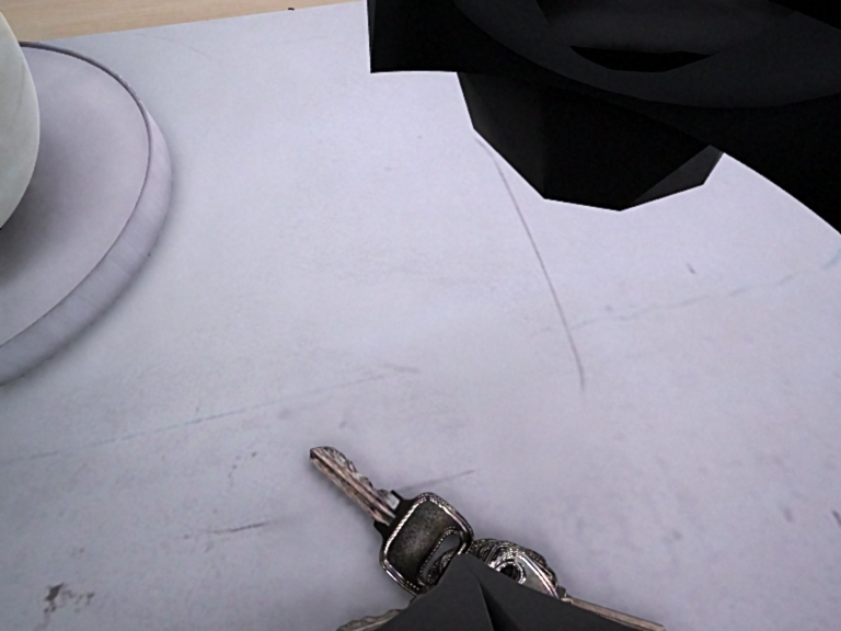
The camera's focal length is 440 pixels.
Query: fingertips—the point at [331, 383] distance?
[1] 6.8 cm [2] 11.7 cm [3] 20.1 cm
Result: [1]
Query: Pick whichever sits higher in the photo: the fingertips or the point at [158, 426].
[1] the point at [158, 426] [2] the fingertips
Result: [1]
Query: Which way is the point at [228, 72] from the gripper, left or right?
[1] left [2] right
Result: [1]
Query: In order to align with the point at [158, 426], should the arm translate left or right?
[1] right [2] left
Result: [2]
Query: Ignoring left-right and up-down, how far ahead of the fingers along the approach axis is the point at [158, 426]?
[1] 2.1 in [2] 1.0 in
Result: [2]
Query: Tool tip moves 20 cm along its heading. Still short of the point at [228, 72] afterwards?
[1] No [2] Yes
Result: [1]
